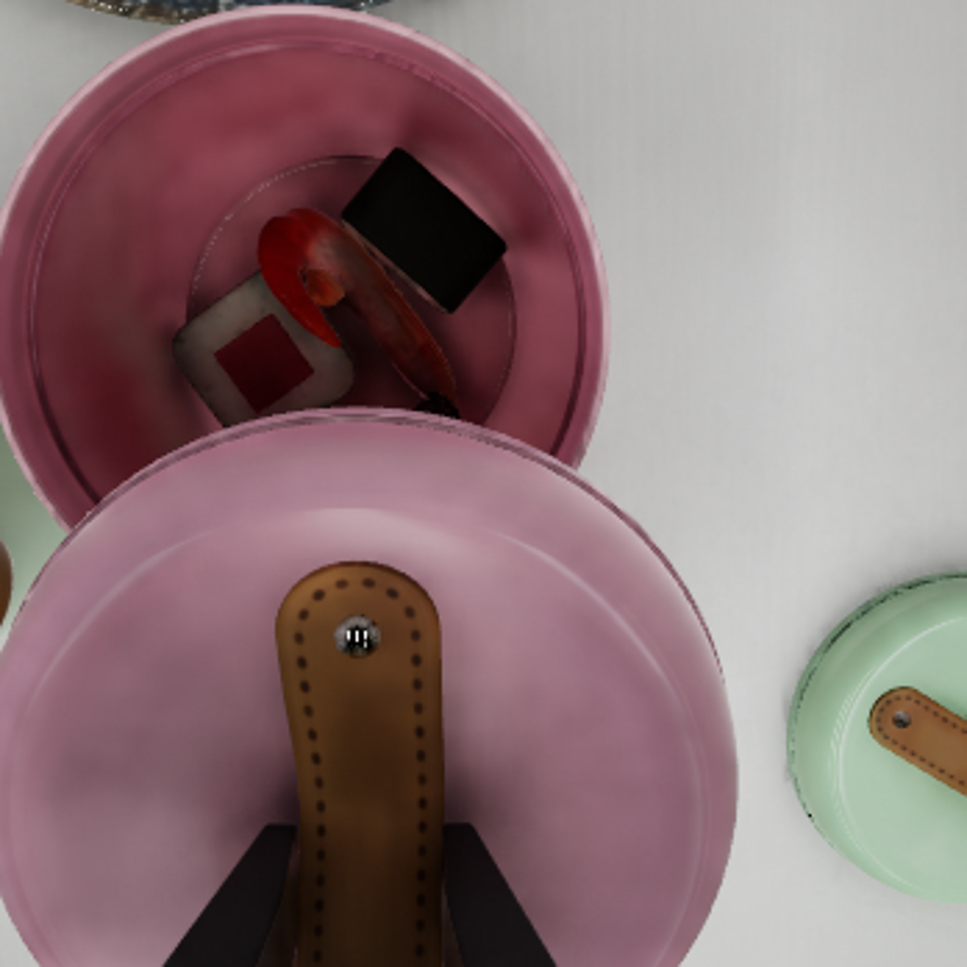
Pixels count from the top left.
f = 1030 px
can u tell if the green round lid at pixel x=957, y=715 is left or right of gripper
Right, no doubt.

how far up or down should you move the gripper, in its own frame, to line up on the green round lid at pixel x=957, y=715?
Move the gripper 3.9 inches down.

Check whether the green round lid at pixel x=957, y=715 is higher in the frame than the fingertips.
Yes.

